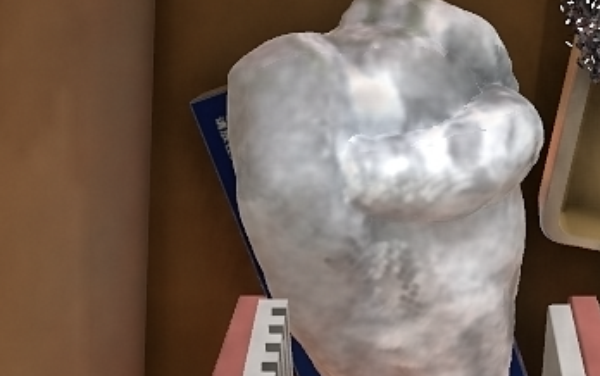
Along the viewing direction, how far away is the spot at x=66, y=231? Give it in m. Digits only.
Answer:
0.204
Need depth of the spot at x=190, y=352 from the camera. Give it in m. Digits only.
Answer:
0.277
What's the z-distance of the spot at x=161, y=283 from the camera? Give it in m. Digits only.
Answer:
0.274
Can you see whether the spot at x=233, y=25 or the spot at x=376, y=338 is farther from the camera?
Answer:
spot at x=233, y=25
